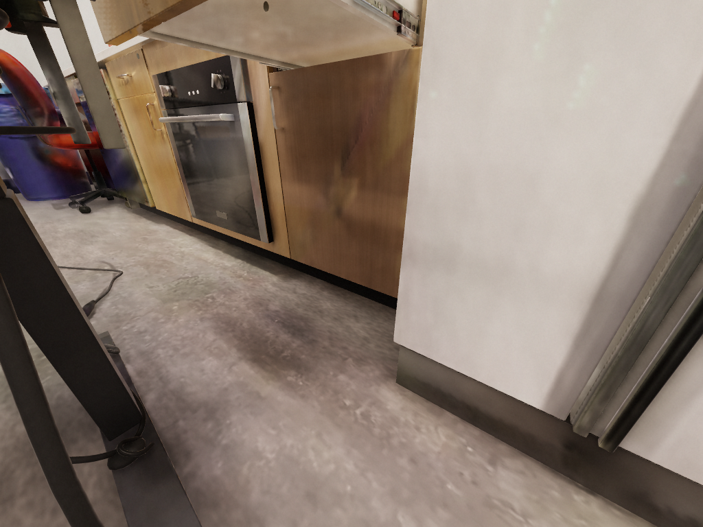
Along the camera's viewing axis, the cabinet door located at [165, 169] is 53.1 inches out.
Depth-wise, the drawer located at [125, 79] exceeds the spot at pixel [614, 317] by 35.7 inches.
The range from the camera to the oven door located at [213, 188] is 42.8 inches.
